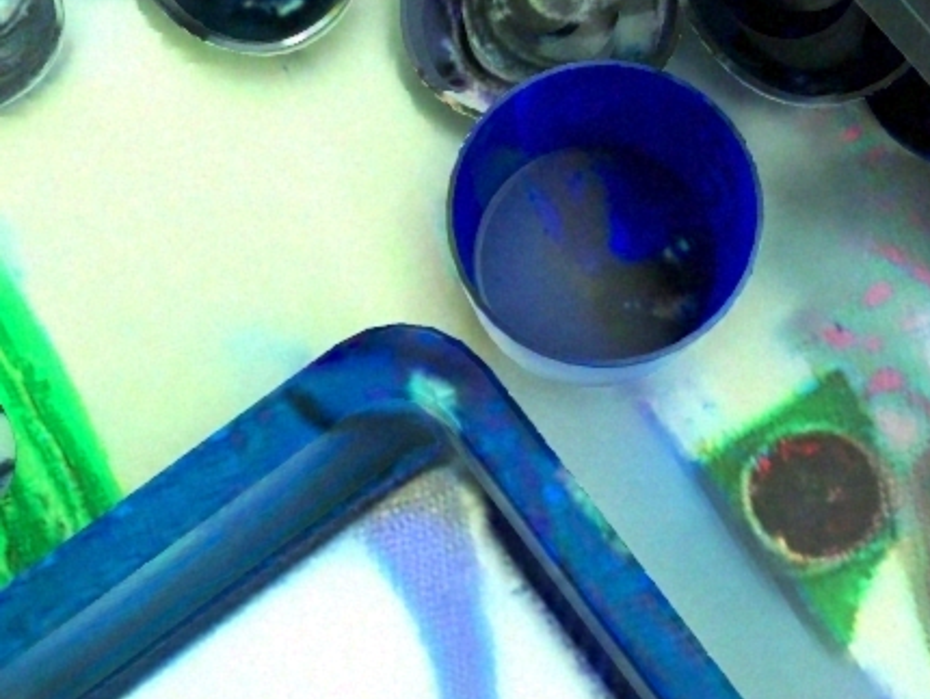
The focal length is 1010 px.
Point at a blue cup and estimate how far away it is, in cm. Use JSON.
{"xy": [604, 213], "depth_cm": 26.1}
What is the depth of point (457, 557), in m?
0.23
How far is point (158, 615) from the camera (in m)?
0.23
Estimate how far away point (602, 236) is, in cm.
26.0
